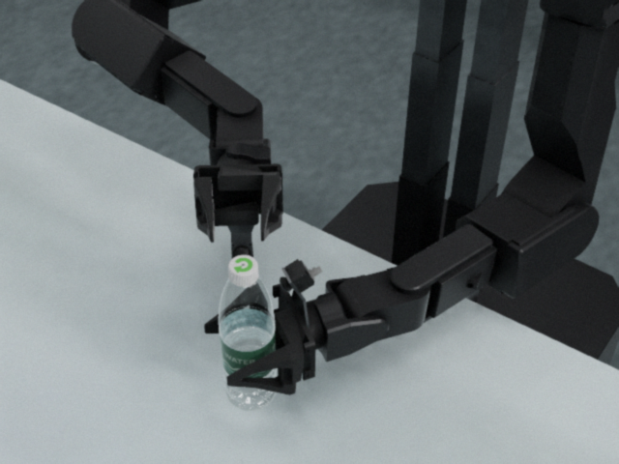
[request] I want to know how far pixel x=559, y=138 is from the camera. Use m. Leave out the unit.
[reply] 1.23
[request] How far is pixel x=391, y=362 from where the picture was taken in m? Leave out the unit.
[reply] 1.24
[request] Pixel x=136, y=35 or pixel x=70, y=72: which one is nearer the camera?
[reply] pixel x=136, y=35
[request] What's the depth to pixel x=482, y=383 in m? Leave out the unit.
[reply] 1.21
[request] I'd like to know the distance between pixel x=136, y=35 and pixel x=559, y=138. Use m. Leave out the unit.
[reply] 0.56
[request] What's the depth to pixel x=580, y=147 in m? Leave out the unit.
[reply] 1.22
